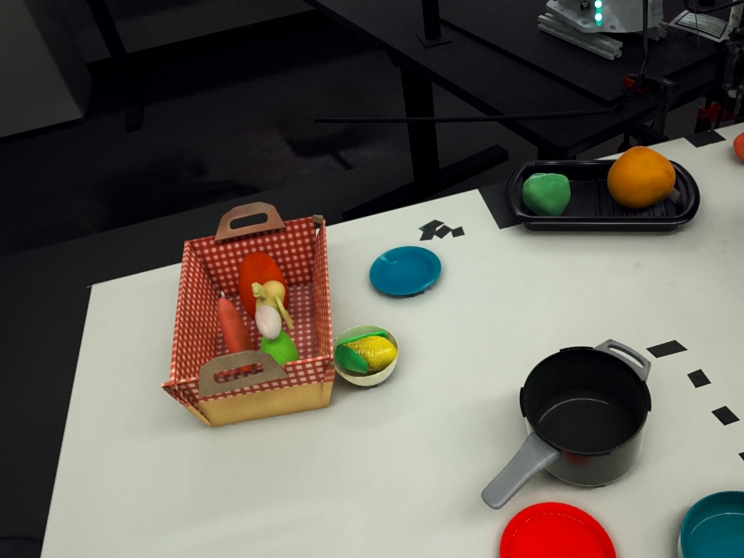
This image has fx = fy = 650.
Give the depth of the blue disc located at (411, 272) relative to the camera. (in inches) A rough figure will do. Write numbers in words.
thirty-five inches
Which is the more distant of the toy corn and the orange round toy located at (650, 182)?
the orange round toy
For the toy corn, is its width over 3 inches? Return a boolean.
false
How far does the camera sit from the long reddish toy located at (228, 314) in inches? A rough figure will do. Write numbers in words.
twenty-nine inches
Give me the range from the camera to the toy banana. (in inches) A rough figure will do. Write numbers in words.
twenty-eight inches
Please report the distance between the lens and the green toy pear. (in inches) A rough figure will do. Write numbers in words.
thirty-five inches
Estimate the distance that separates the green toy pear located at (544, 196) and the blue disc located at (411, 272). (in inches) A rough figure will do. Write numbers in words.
eight inches
